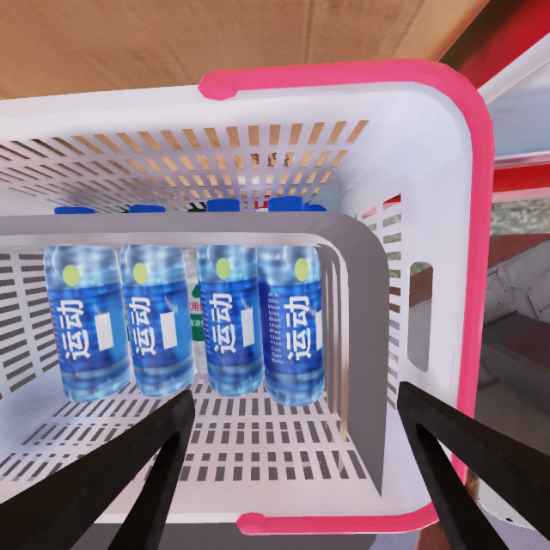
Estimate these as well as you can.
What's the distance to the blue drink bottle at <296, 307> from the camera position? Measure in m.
0.234 meters

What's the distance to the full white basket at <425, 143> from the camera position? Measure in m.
0.150 meters

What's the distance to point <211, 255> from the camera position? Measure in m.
0.245 meters

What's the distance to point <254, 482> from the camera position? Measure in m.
0.199 meters

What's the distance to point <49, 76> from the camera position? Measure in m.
0.210 meters

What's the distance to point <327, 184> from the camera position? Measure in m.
0.238 meters

